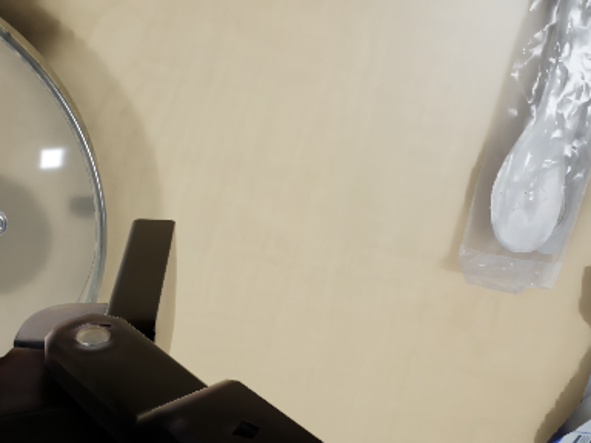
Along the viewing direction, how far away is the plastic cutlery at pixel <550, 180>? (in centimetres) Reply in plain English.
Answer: Looking through the camera, the plastic cutlery at pixel <550, 180> is about 39.6 cm away.
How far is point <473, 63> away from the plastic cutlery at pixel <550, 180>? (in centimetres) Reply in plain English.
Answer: Straight-line distance, point <473, 63> to the plastic cutlery at pixel <550, 180>: 6.0 cm.
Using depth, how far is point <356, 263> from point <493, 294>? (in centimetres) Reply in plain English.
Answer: The real-world distance between point <356, 263> and point <493, 294> is approximately 6.7 cm.
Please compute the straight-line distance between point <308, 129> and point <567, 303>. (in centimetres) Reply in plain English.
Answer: The real-world distance between point <308, 129> and point <567, 303> is approximately 15.1 cm.
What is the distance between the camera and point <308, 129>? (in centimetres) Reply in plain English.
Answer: Point <308, 129> has a depth from the camera of 39.0 cm.
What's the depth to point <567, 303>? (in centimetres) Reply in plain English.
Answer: Measured from the camera, point <567, 303> is 43.4 cm away.
